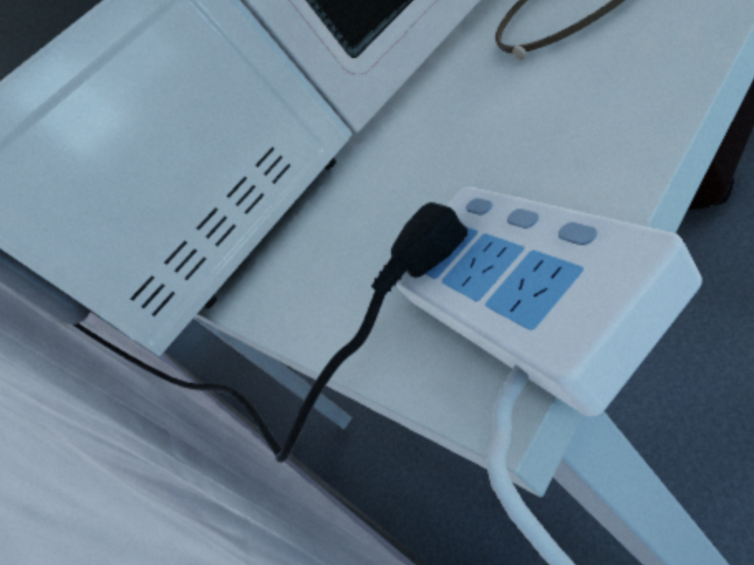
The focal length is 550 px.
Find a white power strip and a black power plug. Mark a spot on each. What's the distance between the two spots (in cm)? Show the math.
White power strip: at (589, 285), depth ≈ 23.5 cm
Black power plug: at (439, 222), depth ≈ 30.4 cm
Gap in the image plane ≈ 6.9 cm
Depth gap = 30.4 - 23.5 = 6.9 cm
Distance = √(gap in the image plane² + depth gap²) = √(6.9² + 6.9²) = 9.8 cm
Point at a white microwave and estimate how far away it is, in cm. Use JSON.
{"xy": [239, 93], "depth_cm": 55.2}
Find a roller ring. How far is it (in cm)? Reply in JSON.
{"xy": [594, 17], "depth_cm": 47.1}
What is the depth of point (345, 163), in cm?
63.0
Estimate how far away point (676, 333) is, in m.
1.109
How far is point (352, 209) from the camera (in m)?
0.527
